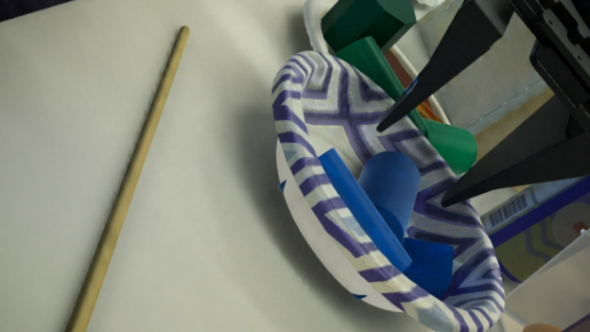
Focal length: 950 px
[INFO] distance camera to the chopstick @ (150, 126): 356 millimetres
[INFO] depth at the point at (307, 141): 377 millimetres
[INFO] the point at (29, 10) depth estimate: 1736 millimetres
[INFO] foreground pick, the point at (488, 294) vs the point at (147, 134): the point at (147, 134)
